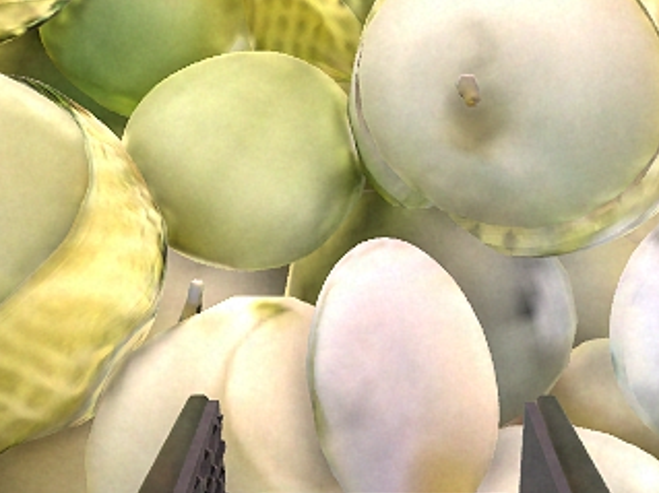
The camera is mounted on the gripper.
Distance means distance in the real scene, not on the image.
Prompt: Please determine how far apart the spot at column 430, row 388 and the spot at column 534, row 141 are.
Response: 0.067 m.

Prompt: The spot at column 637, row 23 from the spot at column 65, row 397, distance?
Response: 0.179 m.

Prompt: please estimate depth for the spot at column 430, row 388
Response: 0.185 m.

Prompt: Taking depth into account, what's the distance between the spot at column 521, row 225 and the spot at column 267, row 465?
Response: 0.097 m.

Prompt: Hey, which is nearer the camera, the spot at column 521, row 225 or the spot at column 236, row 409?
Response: The spot at column 236, row 409.

